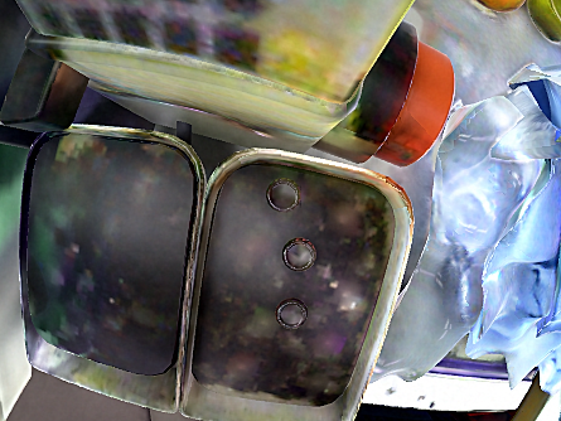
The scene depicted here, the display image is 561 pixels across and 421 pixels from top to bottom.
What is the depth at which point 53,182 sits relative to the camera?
11.3cm

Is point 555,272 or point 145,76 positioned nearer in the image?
point 145,76

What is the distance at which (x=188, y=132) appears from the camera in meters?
0.18

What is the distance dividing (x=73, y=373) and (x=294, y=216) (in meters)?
0.14

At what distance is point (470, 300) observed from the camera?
0.670ft

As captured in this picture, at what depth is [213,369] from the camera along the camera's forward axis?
0.428ft

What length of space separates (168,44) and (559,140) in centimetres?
17.1

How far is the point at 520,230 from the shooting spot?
17.4cm

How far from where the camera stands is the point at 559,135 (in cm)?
10.8

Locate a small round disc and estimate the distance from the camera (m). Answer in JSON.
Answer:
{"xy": [293, 319], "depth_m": 0.128}

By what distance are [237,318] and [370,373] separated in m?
0.07

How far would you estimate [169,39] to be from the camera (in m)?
0.07

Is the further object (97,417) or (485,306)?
(97,417)

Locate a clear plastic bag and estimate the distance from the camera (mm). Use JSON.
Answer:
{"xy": [475, 198], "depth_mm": 187}

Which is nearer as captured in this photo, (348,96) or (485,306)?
(348,96)

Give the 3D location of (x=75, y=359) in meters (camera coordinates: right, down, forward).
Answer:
(-0.107, 0.075, 0.125)

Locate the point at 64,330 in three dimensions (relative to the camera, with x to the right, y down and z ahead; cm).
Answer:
(-10.3, 5.5, 11.7)

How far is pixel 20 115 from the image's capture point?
82mm

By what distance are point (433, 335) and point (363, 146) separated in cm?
16.8
